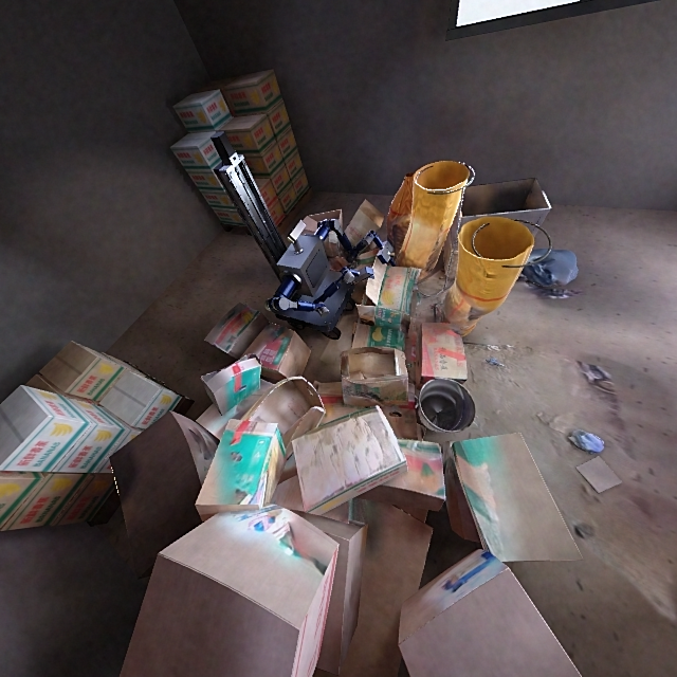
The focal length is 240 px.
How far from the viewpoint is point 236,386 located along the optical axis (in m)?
1.50

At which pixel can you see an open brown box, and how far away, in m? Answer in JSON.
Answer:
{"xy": [379, 381], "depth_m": 1.418}

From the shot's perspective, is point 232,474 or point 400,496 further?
point 400,496

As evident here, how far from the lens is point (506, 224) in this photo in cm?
123.7

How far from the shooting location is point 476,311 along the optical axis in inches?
56.32

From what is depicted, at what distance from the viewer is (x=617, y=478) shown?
1.25m

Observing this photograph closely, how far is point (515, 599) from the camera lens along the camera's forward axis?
714mm

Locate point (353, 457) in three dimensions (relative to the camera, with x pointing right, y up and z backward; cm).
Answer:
(6.4, -49.8, -100.2)

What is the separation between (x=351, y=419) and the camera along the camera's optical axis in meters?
1.13

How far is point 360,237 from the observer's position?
6.434ft

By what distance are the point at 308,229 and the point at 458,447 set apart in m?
1.76

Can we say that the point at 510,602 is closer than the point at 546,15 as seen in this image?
Yes

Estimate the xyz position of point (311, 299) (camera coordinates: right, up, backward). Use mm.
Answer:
(-209, 299, -1854)

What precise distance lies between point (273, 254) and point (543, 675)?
6.438ft

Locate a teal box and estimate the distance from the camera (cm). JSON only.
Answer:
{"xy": [246, 473], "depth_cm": 98.4}

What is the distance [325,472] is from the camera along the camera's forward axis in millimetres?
992

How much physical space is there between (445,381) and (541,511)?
25.58 inches

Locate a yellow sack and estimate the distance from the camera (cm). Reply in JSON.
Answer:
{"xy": [504, 240], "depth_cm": 129.8}

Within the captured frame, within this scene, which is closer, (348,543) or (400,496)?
(348,543)

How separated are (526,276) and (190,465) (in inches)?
100.42

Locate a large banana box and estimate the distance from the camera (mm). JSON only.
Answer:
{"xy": [350, 451], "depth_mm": 1022}
